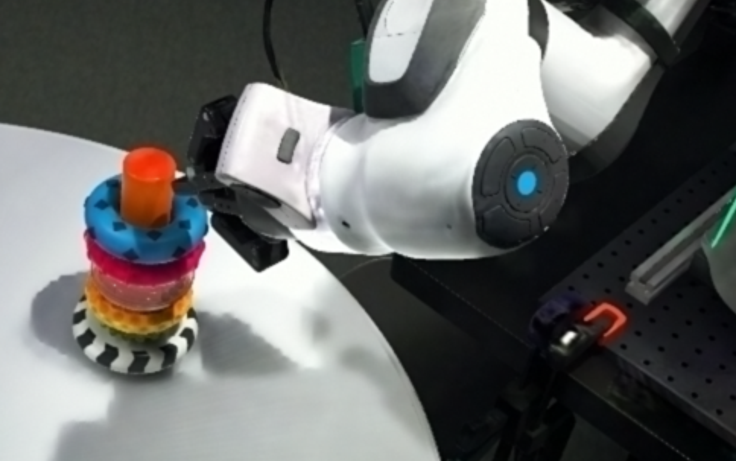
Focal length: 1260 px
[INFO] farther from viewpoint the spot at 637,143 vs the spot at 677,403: the spot at 637,143
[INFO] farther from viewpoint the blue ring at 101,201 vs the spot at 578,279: the spot at 578,279
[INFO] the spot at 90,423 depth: 1020 mm
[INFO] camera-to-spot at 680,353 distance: 1147 mm
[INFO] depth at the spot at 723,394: 1116 mm
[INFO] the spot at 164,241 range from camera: 972 mm
